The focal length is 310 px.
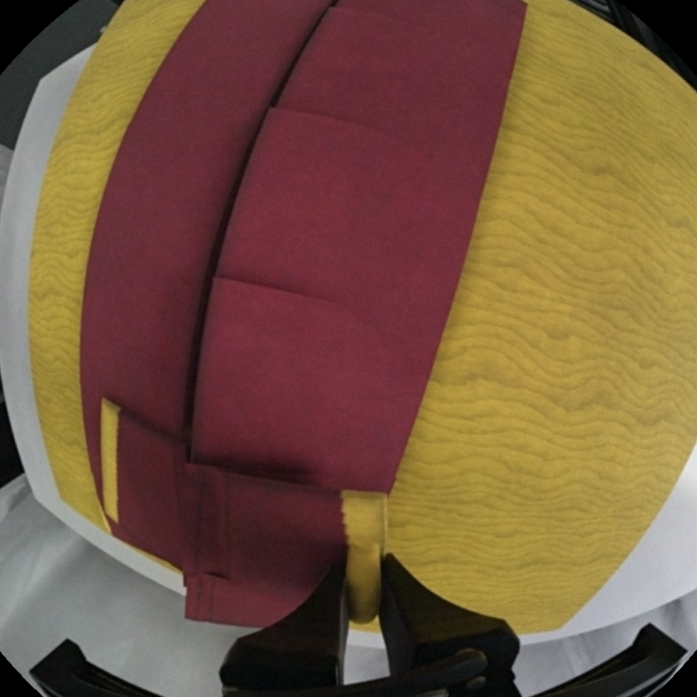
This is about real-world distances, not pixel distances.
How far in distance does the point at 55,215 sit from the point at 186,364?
0.496 ft

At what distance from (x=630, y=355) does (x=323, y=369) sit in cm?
14.3

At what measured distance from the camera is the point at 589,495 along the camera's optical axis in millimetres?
121

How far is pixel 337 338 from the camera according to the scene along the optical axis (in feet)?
0.341

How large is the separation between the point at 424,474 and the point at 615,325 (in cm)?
11.3

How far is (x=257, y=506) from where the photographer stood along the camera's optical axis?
0.093 meters

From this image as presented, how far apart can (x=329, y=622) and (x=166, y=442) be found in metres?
0.109

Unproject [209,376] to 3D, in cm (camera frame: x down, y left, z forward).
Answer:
(0.9, 4.7, 9.7)

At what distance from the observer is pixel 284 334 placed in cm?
10.0

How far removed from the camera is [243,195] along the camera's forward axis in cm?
9.3

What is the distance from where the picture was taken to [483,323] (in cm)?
11.2

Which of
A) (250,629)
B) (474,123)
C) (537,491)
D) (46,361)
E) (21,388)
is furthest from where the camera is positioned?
(250,629)

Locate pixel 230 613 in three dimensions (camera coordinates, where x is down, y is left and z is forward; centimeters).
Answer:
(13.2, 6.0, 10.8)

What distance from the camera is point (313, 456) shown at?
11.1cm

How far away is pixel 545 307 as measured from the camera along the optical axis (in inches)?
4.25

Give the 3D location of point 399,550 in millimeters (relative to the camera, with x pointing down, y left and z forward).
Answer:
(106, -27, 138)

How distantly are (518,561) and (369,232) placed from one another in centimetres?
19.2

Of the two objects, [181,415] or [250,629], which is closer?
[181,415]

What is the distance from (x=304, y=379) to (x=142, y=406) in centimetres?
9.0

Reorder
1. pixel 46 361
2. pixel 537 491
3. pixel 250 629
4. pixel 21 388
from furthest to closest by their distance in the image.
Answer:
1. pixel 250 629
2. pixel 21 388
3. pixel 46 361
4. pixel 537 491

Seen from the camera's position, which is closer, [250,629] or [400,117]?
[400,117]

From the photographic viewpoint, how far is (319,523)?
0.307 feet

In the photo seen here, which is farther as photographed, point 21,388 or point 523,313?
point 21,388
